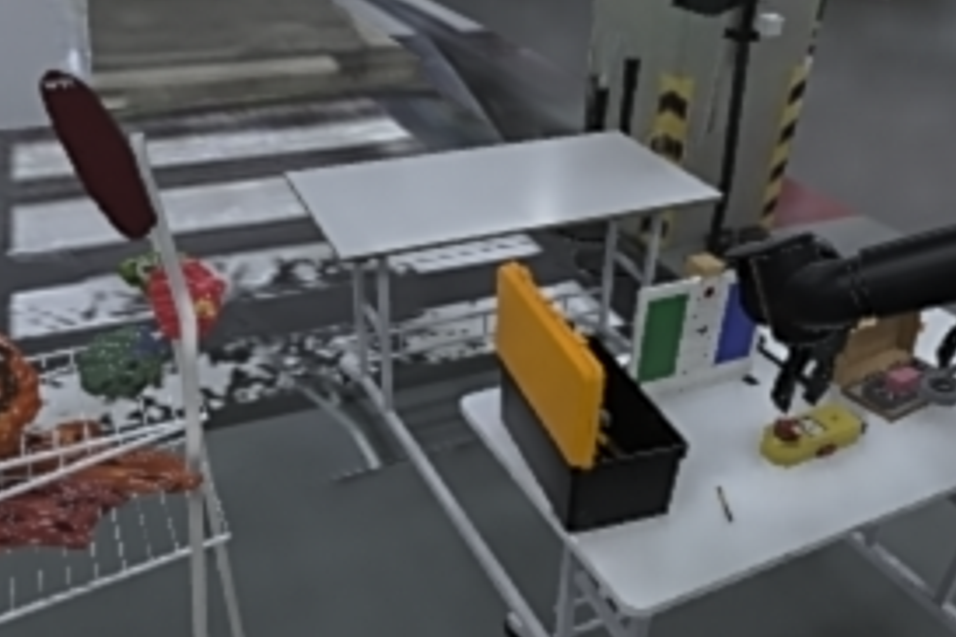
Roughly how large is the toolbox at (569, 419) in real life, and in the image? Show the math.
True span ~ 41.0 cm
Edges: (494, 331), (653, 517)
Span in the image = sqrt((653 - 494)**2 + (517 - 331)**2) = 245 px
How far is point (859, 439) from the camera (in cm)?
156.4
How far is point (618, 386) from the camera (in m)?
1.494
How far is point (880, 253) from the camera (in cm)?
92.2
